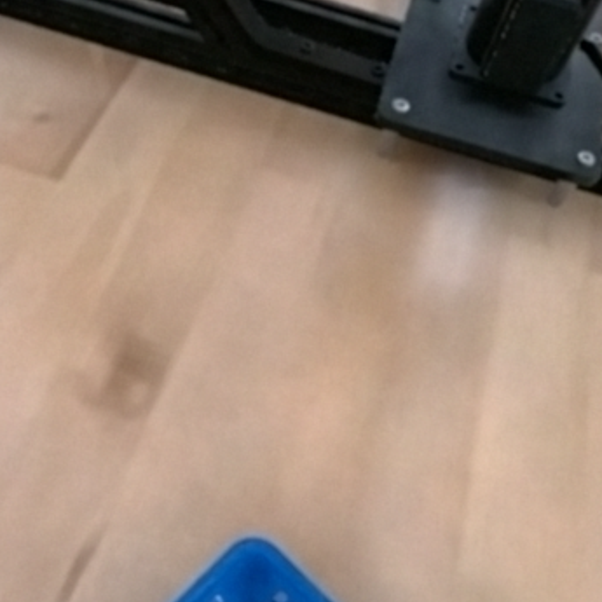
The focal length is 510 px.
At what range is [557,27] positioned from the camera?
0.956ft

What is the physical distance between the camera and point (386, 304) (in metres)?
0.27

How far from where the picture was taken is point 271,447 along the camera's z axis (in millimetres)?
211

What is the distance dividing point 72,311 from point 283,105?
0.609 feet

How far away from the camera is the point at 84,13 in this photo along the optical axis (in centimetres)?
34.5

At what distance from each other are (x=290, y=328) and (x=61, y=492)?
0.13 metres

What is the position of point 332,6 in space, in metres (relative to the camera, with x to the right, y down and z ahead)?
(0.016, -0.167, 0.380)

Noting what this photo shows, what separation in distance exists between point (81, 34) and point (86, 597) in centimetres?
32.6

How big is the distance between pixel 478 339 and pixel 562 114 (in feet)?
0.49

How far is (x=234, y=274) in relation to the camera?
266 mm

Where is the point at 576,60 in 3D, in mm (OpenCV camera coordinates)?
(164, -130, 372)

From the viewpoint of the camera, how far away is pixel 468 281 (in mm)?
287

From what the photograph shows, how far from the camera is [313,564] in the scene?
182 millimetres

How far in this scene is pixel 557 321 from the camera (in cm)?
27.9

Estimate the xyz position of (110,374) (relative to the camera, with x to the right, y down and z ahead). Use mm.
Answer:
(-85, 36, 221)

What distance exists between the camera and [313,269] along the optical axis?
0.28 m
